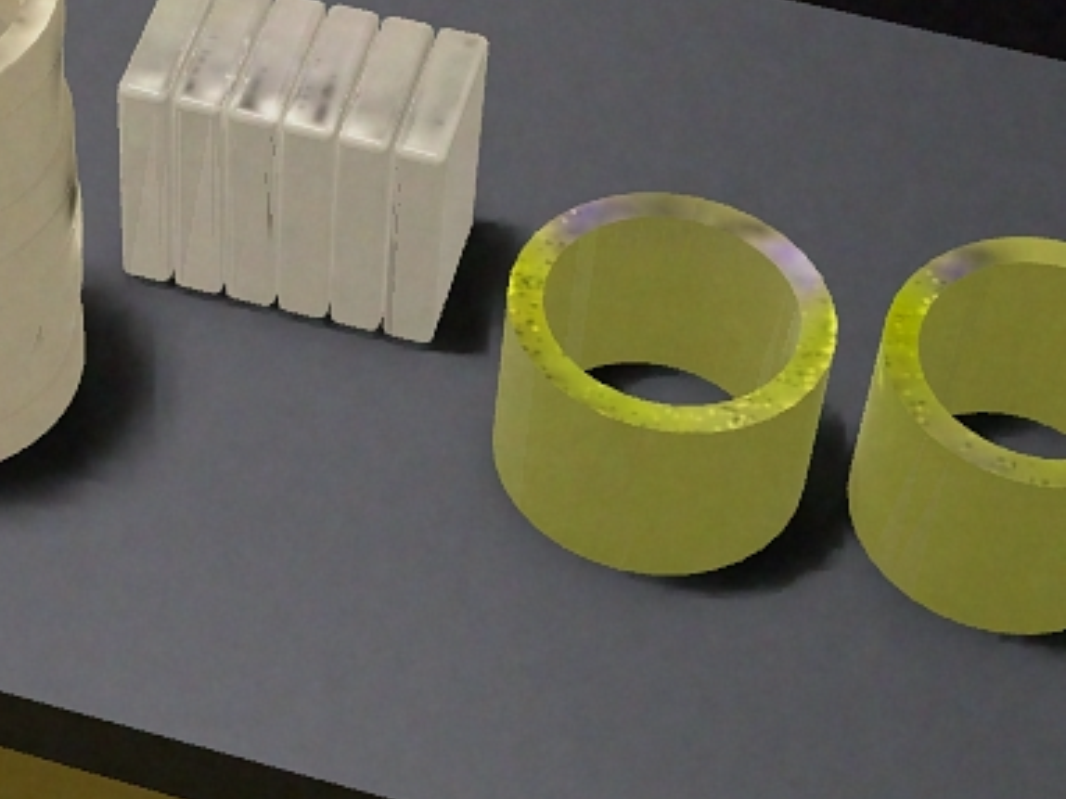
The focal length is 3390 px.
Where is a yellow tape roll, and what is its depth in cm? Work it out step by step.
Pixel: (761, 313)
Opposite edges: (643, 572), (685, 195)
Size in the image = √((685 − 643)² + (572 − 195)²) = 379 px
True size ≈ 11.4 cm
Depth = focal length × true size ÷ size in the image = 3390 × 11.4 ÷ 379 = 102.0 cm
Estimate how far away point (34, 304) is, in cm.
99.8
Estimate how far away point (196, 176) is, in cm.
104.3
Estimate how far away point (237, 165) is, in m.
1.033
